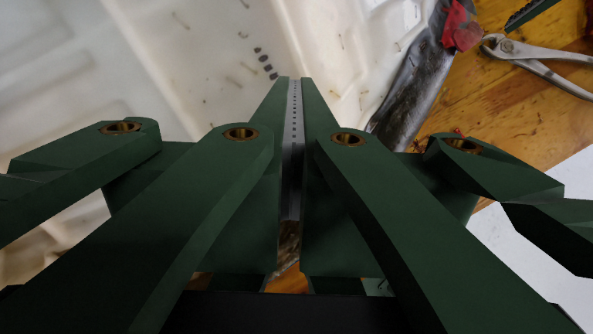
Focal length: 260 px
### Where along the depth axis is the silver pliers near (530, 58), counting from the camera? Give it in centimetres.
~29.0 cm

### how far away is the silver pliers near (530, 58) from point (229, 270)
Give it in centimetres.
~38.8 cm

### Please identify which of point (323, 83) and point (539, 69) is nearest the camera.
point (323, 83)

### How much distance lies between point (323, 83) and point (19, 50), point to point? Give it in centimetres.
~14.8 cm

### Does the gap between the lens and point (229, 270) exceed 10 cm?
no

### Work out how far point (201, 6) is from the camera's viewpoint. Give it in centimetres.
~12.0 cm

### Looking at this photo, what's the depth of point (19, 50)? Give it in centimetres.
~12.4 cm

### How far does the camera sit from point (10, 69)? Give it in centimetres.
~12.7 cm

